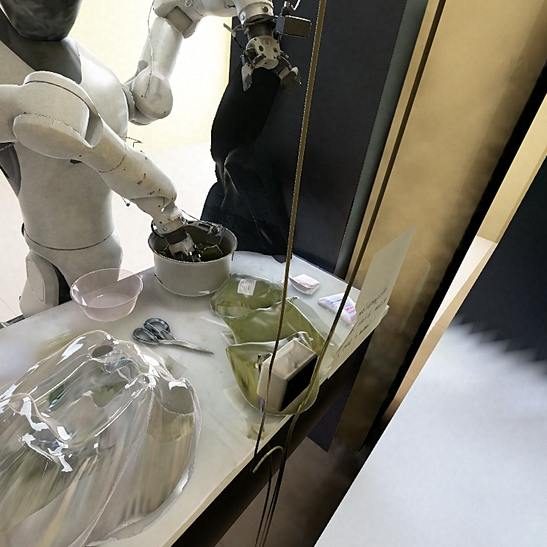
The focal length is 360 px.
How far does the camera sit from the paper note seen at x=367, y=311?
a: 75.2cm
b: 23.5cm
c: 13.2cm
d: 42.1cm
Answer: a
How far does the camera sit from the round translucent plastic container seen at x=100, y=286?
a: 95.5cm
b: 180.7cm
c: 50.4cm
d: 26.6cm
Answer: a
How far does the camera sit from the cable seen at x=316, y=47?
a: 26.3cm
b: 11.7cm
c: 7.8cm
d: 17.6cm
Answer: a
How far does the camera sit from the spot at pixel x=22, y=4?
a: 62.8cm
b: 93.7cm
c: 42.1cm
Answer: a
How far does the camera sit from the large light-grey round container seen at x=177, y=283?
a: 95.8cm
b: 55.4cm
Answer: a
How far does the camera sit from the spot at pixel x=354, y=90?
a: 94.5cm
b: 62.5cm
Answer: a
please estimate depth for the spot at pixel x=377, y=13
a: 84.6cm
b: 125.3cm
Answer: a
